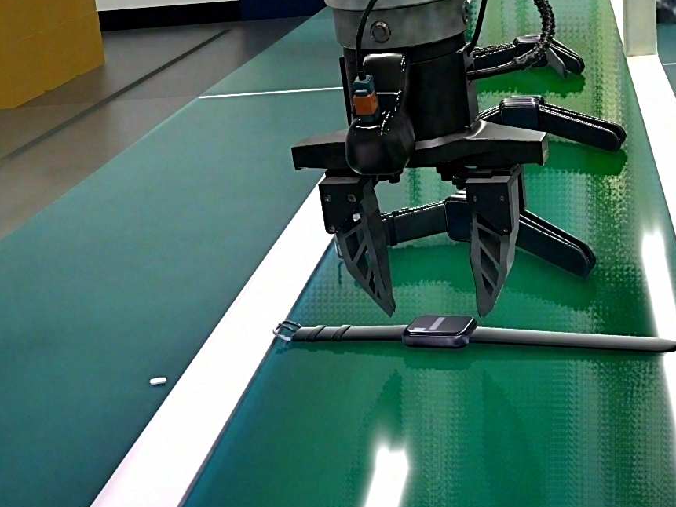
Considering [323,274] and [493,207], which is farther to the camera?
[323,274]

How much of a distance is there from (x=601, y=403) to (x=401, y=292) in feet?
0.803

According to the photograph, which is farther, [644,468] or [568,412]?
[568,412]

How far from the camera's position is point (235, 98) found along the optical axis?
1.814 m

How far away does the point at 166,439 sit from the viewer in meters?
0.737

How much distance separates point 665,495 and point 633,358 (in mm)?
176

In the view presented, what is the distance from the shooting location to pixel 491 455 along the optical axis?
2.263 ft

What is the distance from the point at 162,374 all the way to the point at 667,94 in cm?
89.0

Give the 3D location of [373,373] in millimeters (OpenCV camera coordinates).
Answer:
(21, 70, 815)

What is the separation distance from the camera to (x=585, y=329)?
853 mm

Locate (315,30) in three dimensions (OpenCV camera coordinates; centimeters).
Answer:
(-4.0, -39.1, 245.4)

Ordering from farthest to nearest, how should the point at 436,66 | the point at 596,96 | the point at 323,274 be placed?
the point at 596,96 → the point at 323,274 → the point at 436,66

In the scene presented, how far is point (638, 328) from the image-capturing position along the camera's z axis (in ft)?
2.773

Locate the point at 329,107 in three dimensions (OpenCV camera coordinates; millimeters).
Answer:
(-10, -176, 1686)

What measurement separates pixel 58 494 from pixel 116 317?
280mm

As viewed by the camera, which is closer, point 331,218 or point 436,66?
point 436,66

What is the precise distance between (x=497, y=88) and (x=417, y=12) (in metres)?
0.987

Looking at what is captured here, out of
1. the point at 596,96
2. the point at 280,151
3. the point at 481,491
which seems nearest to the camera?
the point at 481,491

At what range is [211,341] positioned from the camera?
88.4cm

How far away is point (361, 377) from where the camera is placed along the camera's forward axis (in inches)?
31.87

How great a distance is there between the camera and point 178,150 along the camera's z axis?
1513 millimetres

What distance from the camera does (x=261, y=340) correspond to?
0.878 m

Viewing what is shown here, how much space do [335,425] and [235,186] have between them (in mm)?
600
